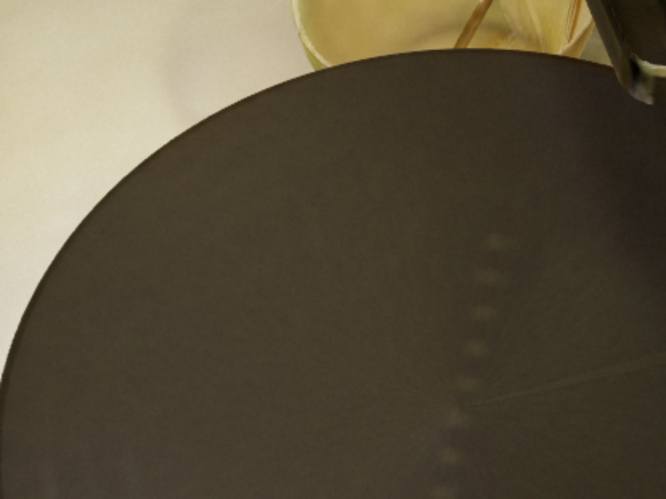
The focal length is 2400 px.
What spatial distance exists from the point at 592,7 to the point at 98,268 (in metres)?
0.241

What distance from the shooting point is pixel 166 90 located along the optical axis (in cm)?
101.7

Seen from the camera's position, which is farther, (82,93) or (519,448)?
(82,93)

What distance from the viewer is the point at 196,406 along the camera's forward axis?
769mm

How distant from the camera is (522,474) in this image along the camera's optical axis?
745mm

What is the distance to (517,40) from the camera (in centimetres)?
101.3

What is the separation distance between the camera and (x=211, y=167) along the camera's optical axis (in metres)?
0.825

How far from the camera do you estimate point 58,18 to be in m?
1.045

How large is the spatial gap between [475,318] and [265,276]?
0.072m

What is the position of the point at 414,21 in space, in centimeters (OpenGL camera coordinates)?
(3.4, 9.6, -101.4)

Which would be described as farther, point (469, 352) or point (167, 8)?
point (167, 8)

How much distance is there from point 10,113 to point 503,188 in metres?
0.284

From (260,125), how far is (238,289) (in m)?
0.069

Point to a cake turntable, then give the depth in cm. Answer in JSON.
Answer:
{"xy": [506, 435], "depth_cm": 75.4}

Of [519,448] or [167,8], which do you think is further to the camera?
[167,8]

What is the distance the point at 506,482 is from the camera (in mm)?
744

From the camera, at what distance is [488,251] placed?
79.6 centimetres

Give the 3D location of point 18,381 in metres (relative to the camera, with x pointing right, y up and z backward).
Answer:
(-0.102, -0.043, -0.780)
